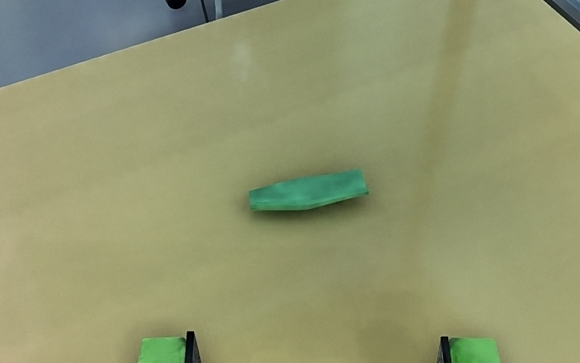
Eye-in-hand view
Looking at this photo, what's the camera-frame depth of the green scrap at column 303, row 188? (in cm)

15.4 cm

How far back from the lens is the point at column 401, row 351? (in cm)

13.4 cm

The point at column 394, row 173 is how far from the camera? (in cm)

16.1 cm

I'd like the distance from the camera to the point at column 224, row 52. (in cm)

18.8 cm

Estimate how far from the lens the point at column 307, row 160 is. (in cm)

16.4 cm

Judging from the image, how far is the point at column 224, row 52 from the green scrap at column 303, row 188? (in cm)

5.1 cm

